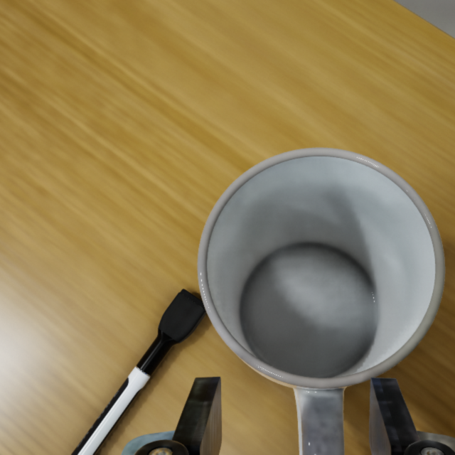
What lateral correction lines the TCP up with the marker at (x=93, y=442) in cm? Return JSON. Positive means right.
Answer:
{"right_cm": -10.2}
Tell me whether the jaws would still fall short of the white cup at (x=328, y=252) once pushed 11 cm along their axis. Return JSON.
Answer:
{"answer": true}
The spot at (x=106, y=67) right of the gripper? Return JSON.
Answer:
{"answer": false}
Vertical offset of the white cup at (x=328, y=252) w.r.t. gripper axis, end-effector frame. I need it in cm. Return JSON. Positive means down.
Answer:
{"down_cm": -0.7}
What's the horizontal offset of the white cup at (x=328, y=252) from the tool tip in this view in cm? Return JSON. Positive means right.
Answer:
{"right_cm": 1.9}
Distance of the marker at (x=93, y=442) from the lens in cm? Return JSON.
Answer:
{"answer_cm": 29.7}
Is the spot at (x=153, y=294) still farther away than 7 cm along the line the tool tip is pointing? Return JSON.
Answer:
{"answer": true}
